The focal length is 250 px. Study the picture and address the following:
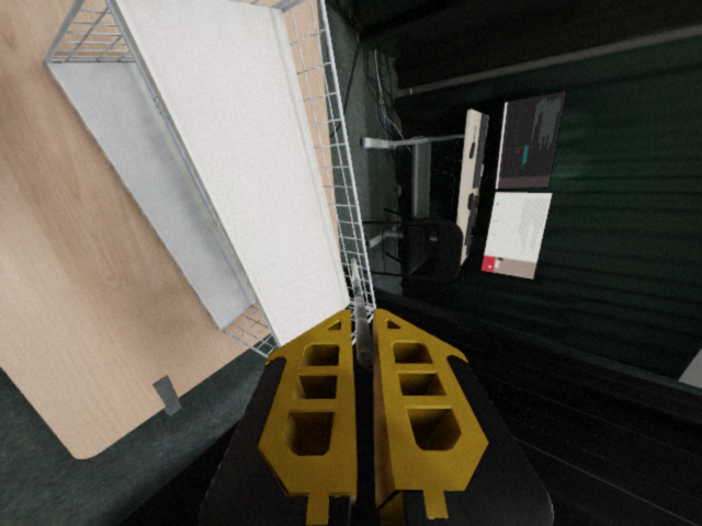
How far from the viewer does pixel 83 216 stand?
30.5cm

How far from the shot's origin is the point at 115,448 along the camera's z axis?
93.0 cm

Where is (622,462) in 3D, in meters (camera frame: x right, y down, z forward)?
(1.137, 0.838, 1.058)

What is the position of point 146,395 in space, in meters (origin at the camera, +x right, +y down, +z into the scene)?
(-0.318, 0.206, 0.393)

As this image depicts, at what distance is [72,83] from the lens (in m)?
0.270

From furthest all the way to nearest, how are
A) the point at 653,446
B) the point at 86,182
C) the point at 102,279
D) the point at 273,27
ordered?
the point at 653,446, the point at 102,279, the point at 86,182, the point at 273,27

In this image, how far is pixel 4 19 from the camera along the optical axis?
0.240m

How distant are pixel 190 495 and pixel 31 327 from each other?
1046 millimetres

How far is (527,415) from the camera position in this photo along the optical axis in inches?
49.60

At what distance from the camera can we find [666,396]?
1062 mm

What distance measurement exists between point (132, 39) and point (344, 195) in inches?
65.32

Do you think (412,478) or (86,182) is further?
(86,182)

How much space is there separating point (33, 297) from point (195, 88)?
304 mm

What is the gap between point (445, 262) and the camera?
1.710 m

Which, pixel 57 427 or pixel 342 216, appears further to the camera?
pixel 342 216

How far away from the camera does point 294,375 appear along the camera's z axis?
69 millimetres

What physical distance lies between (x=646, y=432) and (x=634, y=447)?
0.159 metres
